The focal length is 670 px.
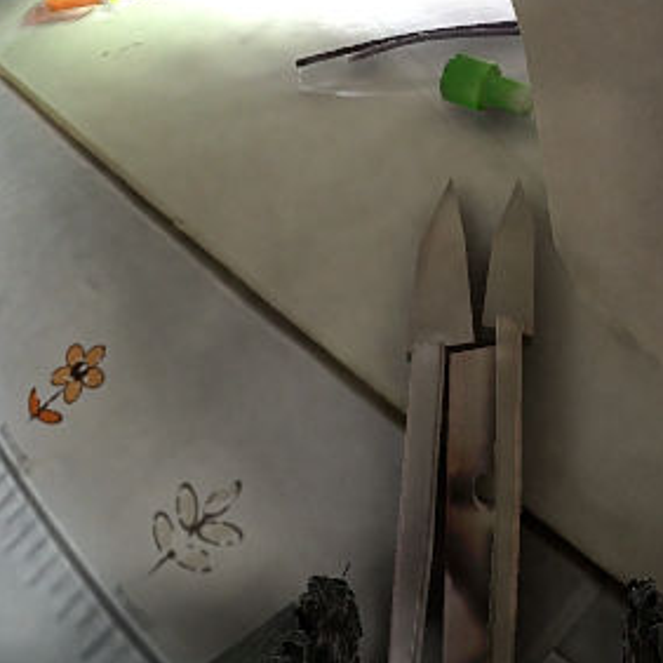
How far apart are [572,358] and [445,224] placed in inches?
1.60

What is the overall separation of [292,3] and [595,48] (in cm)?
15.9

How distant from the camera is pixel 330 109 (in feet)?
0.585

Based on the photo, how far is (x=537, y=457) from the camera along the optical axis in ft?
0.381

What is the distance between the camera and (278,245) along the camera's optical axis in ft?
0.508

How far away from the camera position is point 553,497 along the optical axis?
11.1 cm

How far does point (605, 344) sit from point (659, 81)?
6.2 cm

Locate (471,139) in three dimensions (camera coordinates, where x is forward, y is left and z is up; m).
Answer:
(0.162, -0.034, 0.049)

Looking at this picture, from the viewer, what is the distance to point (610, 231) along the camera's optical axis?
0.111m

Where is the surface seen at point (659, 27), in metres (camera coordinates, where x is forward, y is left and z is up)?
(0.069, -0.037, 0.038)

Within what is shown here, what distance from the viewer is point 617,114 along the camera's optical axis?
0.292ft

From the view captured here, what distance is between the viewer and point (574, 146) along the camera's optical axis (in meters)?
0.104

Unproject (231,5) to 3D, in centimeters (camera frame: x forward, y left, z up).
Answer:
(22.3, 4.0, 11.6)

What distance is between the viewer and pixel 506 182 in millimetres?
153

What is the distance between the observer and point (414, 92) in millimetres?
176
